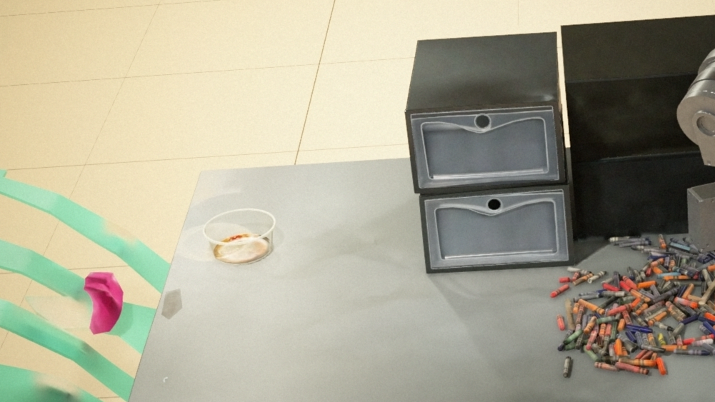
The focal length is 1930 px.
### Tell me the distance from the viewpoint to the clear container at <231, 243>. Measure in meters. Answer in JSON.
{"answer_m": 3.17}

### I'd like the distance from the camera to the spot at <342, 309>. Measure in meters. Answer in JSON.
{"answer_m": 3.03}

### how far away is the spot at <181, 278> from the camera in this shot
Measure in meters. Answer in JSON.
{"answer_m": 3.18}

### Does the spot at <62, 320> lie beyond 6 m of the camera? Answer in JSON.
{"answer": false}

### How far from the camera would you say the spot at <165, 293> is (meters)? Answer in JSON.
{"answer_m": 3.14}

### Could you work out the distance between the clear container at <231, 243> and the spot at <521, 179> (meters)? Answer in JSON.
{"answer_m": 0.50}

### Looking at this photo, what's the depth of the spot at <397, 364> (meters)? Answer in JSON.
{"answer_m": 2.87}

